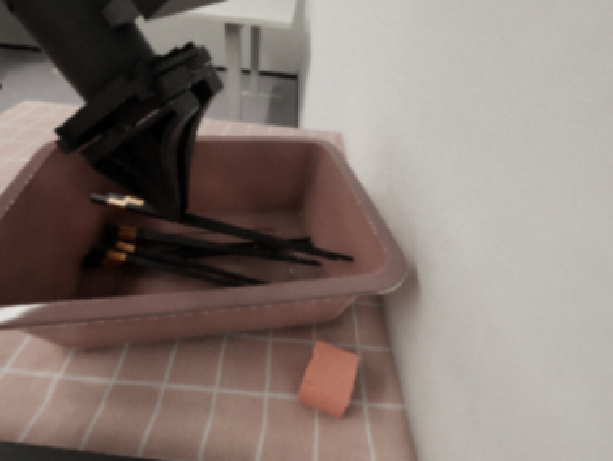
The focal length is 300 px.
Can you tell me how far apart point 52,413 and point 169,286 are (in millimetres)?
124

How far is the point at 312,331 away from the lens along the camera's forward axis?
270 mm

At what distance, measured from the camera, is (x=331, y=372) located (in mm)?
212

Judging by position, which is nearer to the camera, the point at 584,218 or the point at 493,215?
the point at 584,218

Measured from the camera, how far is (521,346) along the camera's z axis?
5.50 inches

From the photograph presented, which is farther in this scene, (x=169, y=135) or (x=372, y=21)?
(x=372, y=21)

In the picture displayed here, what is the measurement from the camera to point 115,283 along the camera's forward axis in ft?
0.892

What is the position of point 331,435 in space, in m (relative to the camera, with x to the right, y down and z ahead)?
(0.015, 0.147, 0.210)

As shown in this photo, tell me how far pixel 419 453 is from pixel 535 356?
0.129 m

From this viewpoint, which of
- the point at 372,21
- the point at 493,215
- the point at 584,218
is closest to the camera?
the point at 584,218

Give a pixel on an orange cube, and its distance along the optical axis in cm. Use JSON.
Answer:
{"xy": [330, 387], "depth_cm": 20.4}

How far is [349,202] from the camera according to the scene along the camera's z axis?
0.957 feet

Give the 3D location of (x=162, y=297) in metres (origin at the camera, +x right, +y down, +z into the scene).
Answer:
(-0.088, 0.042, 0.173)

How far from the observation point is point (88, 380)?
20.8cm

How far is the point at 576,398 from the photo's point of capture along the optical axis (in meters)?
0.114

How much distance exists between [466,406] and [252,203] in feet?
0.946

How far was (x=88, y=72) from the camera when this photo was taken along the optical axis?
0.172 m

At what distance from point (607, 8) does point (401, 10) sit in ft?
0.853
